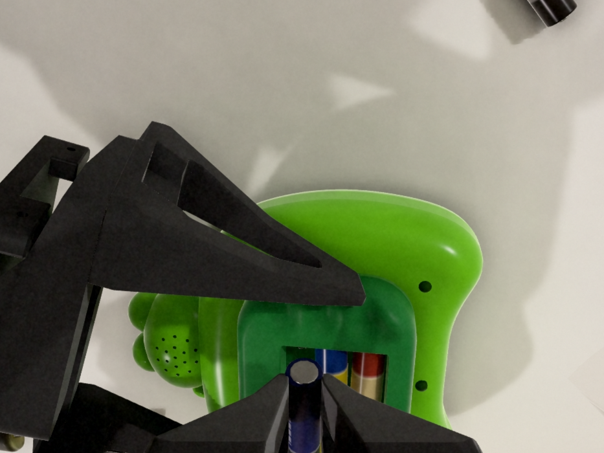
Give the depth of point <402, 136> relative to the camera.
=> ~8.4 inches
Point <603, 10> — depth?
=> ~7.5 inches
Looking at this photo, what's the depth of point <562, 181>?
=> ~8.4 inches
Estimate the distance that separates point <402, 136> and point <388, 226>.
=> ~1.7 inches
